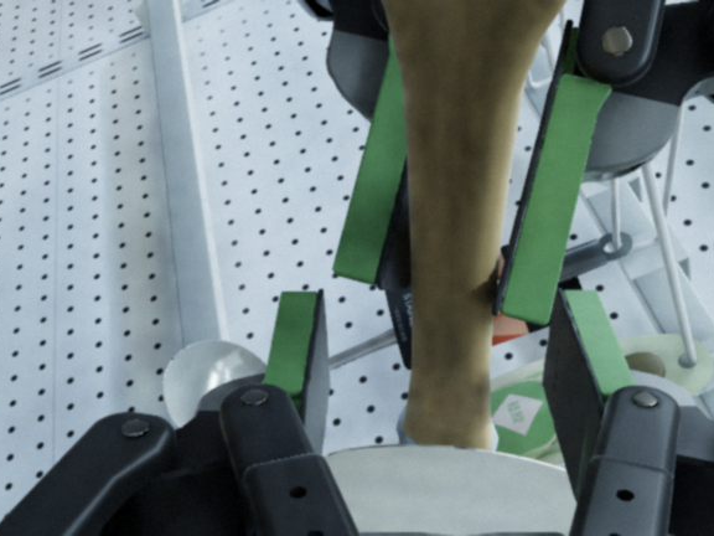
sideways offset point x=684, y=381 vs gripper
[A] 15.0cm left
[B] 15.0cm right
=> B
What translation, sideways and vertical only, points the jaws at point x=410, y=483?
[A] 0.5cm left, 5.0cm up
[B] 0.5cm left, 5.0cm down
=> B
Estimate the left/right move needed to align the gripper with point x=600, y=258.
[A] 11.7cm right
[B] 11.7cm left
=> A
Along the approach direction, how far is point x=410, y=483 past the fingertips (centimeters)?
=> 1.3cm
